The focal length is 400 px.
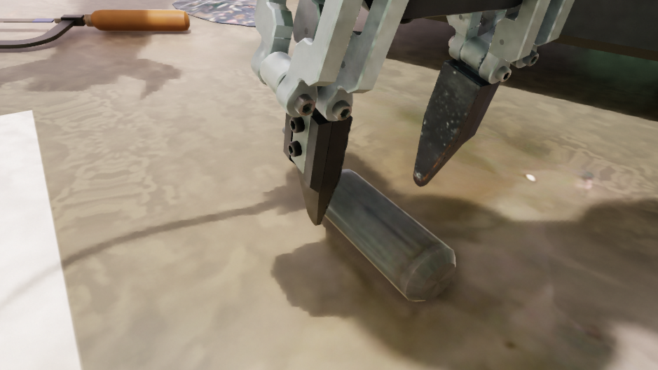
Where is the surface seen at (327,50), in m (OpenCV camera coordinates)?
(0.000, -0.030, 0.090)

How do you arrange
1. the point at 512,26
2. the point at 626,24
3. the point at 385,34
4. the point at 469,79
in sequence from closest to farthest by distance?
the point at 385,34
the point at 512,26
the point at 469,79
the point at 626,24

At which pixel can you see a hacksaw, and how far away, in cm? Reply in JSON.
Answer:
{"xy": [141, 21], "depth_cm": 46.1}

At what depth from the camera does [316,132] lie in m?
0.12

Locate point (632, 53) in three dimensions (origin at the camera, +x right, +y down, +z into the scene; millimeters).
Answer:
(240, -104, 313)

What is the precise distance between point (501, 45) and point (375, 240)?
0.09 metres

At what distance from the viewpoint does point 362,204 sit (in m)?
0.18

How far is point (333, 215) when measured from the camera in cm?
19.2

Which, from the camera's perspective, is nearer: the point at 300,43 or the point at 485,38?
the point at 300,43

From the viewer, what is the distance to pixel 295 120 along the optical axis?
0.407 feet

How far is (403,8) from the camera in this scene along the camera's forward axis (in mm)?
93

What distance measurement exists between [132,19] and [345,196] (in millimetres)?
404

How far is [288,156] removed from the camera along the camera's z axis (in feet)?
0.47

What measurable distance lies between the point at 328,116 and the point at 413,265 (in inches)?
2.84

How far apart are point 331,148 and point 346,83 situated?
0.086 ft

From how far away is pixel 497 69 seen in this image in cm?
14.4

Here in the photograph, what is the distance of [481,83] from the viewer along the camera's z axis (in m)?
0.15

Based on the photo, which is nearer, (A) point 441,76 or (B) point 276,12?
(B) point 276,12
